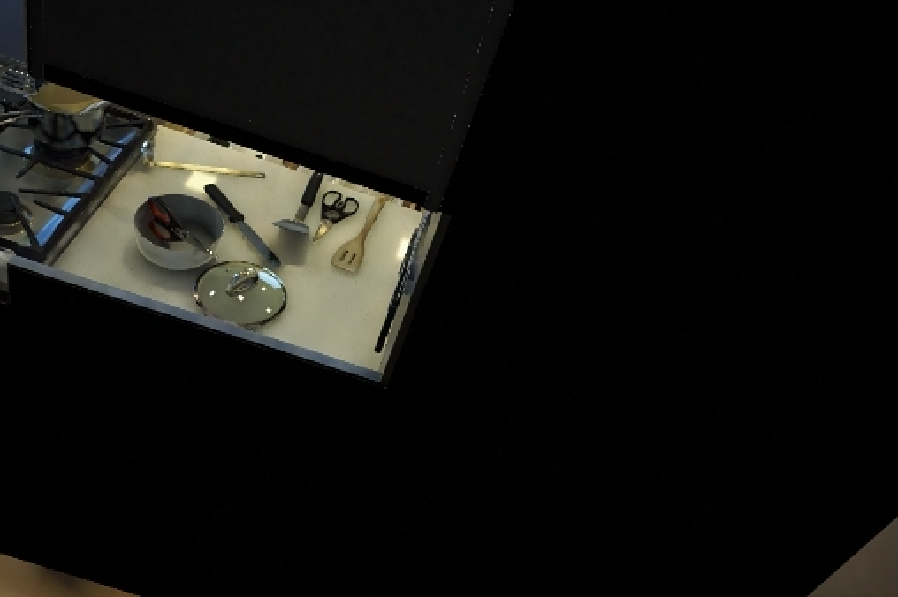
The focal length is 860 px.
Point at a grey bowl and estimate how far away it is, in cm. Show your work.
Pixel: (177, 256)
Edges: (134, 220), (192, 268)
Size in pixels = √((192 − 134)² + (268 − 220)²) = 75 px
Real size ≈ 15.4 cm
Depth = focal length × real size / size in pixels = 860 × 15.4 / 75 = 176.6 cm
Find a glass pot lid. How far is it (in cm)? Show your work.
Pixel: (248, 288)
Edges: (197, 279), (284, 308)
Size in pixels = √((284 − 197)² + (308 − 279)²) = 92 px
Real size ≈ 18.2 cm
Depth = focal length × real size / size in pixels = 860 × 18.2 / 92 = 170.1 cm
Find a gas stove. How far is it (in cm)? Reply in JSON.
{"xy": [142, 124], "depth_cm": 198.3}
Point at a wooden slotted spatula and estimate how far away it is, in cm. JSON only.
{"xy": [379, 202], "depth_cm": 206.1}
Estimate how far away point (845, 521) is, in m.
1.544
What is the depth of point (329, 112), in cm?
119.9
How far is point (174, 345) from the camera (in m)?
1.548
